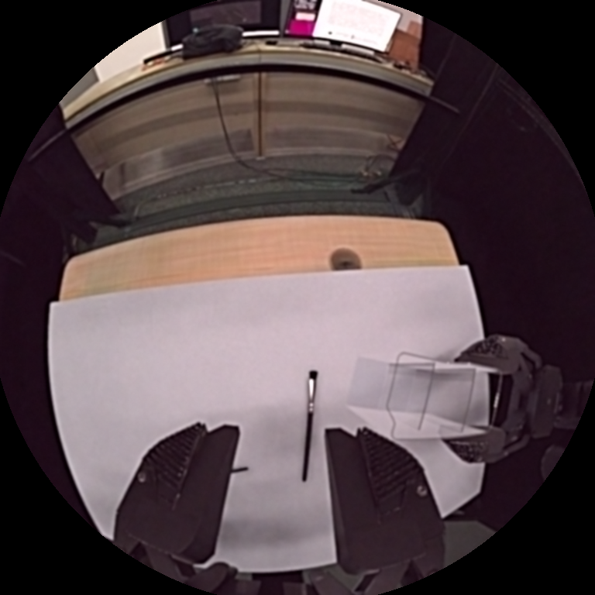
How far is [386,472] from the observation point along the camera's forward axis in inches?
2.48

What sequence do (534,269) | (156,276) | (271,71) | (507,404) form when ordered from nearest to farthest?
(156,276) → (271,71) → (534,269) → (507,404)

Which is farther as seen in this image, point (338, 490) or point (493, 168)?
point (493, 168)

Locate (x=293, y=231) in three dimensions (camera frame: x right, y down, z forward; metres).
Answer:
(-0.006, -0.099, 0.306)

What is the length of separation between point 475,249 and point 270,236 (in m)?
1.29

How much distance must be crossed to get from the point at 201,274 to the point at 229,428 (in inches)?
8.77

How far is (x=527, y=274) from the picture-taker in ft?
1.96

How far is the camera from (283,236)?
0.992 ft

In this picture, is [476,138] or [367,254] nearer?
[367,254]

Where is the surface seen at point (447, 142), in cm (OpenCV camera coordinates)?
(71.3, -73.9, 63.5)

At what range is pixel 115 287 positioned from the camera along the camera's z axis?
251 mm

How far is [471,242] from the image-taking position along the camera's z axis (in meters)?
0.95

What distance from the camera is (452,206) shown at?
1015mm

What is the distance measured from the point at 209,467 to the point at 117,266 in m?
0.35

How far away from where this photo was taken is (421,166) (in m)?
0.87

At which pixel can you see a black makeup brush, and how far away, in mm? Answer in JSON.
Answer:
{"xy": [313, 378], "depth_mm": 229}

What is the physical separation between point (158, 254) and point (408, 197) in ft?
4.26

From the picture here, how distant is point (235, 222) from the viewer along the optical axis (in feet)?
0.98
